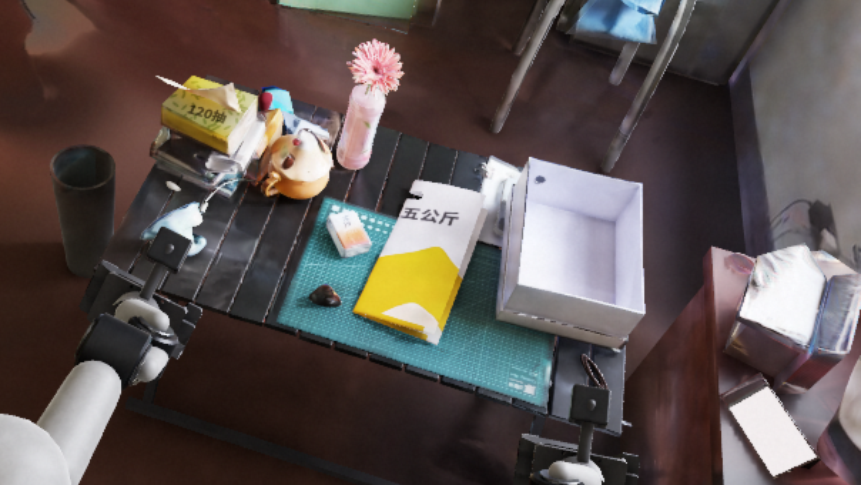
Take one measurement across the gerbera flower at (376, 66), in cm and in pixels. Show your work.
Actual size ≈ 8.6 cm
Edges: (353, 52), (396, 78)
Size in pixels = √((396 - 353)² + (78 - 52)²) = 50 px
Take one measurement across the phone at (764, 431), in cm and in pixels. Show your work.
Actual size ≈ 7.2 cm
Edges: (749, 442), (789, 415)
Size in pixels = √((789 - 749)² + (442 - 415)²) = 48 px
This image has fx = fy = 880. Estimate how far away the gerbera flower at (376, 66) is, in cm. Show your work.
Distance = focal length × actual size / size in pixels = 880 × 8.6 / 50 = 151.4 cm
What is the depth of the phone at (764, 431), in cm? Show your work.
Distance = focal length × actual size / size in pixels = 880 × 7.2 / 48 = 132.0 cm
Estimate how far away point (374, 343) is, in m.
1.405
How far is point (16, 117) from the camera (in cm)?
226.3
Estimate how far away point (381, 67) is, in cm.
149.2
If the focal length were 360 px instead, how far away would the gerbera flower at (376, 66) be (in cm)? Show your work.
Distance = focal length × actual size / size in pixels = 360 × 8.6 / 50 = 61.9 cm
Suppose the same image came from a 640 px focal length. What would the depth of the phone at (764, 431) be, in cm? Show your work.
Distance = focal length × actual size / size in pixels = 640 × 7.2 / 48 = 96.0 cm
